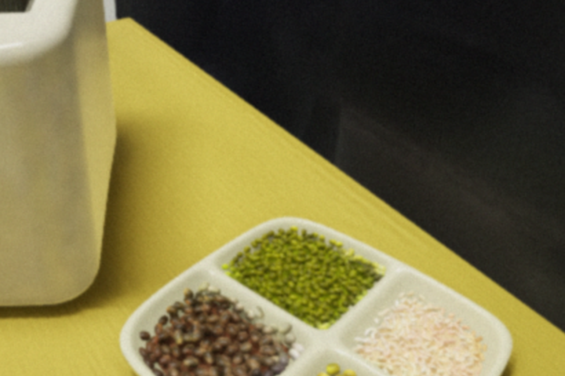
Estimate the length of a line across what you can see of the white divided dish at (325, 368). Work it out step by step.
Actual size ≈ 20.1 cm
Edges: (120, 343), (512, 343)
Size in pixels = 512 − 120 = 392 px
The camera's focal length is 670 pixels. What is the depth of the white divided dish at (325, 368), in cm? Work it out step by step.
Depth = focal length × actual size ÷ size in pixels = 670 × 20.1 ÷ 392 = 34.4 cm
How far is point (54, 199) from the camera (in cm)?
34.1
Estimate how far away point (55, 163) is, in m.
0.331
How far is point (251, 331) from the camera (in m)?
0.353
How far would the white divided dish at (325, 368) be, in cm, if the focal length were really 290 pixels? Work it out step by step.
Depth = focal length × actual size ÷ size in pixels = 290 × 20.1 ÷ 392 = 14.9 cm
